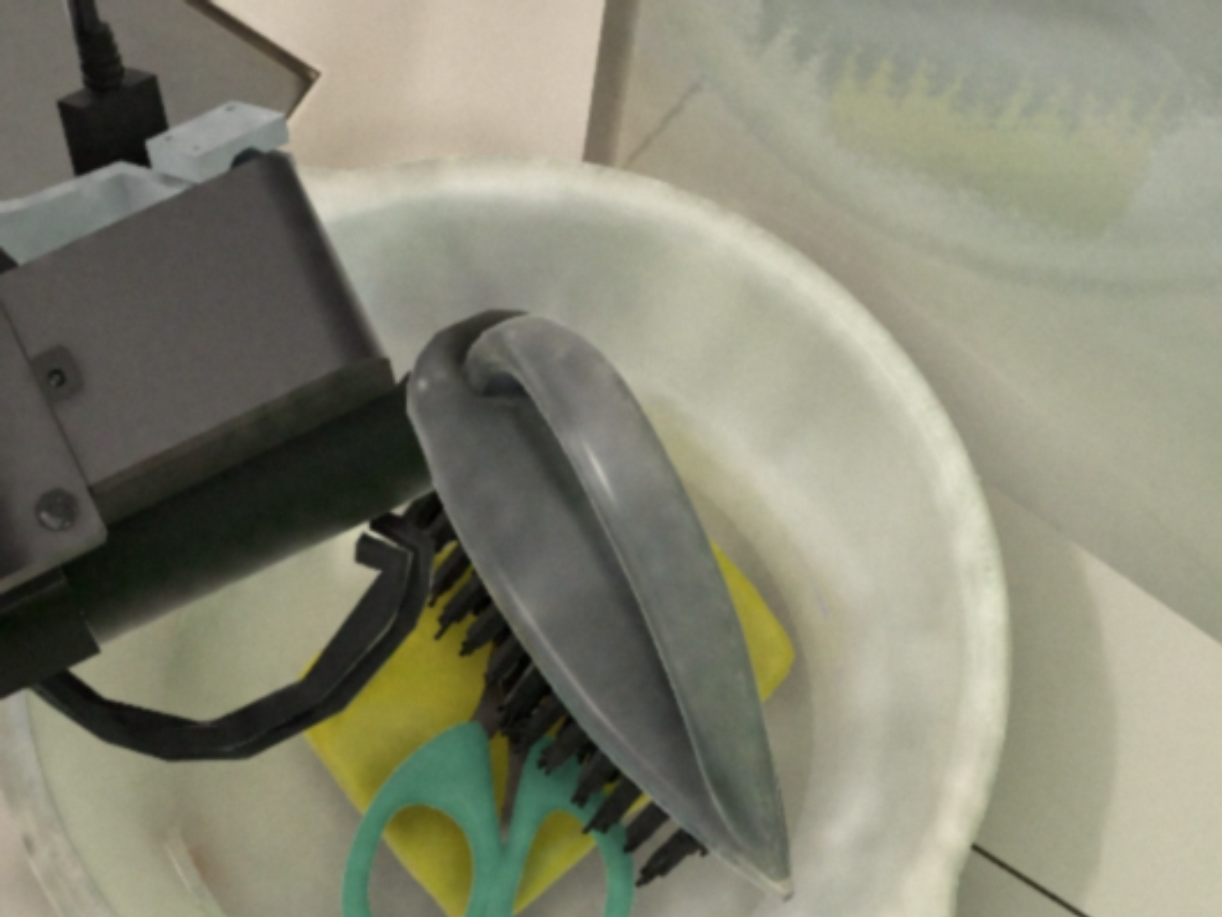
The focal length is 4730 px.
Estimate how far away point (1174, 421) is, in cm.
96.1
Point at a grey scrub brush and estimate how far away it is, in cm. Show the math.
Location: (539, 523)
Endpoints: (458, 323), (685, 855)
Span in the image = √((685 − 458)² + (855 − 323)²) = 578 px
True span ≈ 12.2 cm
Depth = focal length × true span / span in the image = 4730 × 12.2 / 578 = 99.8 cm
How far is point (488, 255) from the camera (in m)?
1.01
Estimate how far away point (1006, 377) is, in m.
1.00
